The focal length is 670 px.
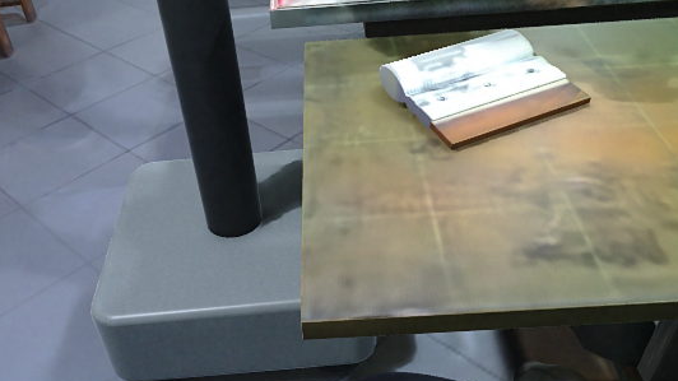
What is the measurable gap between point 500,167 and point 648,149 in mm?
124

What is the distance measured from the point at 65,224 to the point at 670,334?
64.36 inches

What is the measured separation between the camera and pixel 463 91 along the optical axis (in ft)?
2.019

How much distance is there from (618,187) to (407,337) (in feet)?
3.681

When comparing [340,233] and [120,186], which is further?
[120,186]

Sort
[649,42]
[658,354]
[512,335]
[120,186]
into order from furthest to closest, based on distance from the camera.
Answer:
1. [120,186]
2. [512,335]
3. [658,354]
4. [649,42]

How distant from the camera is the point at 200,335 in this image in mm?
1356

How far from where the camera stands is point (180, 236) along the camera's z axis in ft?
4.941

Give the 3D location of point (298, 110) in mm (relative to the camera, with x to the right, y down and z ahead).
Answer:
(-149, -297, 2461)

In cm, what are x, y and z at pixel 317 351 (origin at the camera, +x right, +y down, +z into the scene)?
(-4.5, 33.9, 141.0)

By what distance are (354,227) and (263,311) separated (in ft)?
2.866

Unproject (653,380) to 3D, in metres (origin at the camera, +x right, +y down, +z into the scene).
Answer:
(0.517, 0.313, 1.119)

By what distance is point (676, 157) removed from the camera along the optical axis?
0.548 meters

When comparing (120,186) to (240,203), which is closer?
(240,203)

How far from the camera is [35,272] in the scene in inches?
71.83

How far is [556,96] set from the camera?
2.011 ft

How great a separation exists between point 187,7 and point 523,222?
0.856 metres

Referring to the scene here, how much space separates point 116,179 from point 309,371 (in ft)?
3.375

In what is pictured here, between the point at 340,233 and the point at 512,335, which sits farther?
the point at 512,335

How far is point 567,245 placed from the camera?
1.549 feet

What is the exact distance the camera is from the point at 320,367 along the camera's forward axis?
4.828 ft

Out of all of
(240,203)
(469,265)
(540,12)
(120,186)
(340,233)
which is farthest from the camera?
(120,186)

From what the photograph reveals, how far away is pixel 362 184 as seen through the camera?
1.771 ft
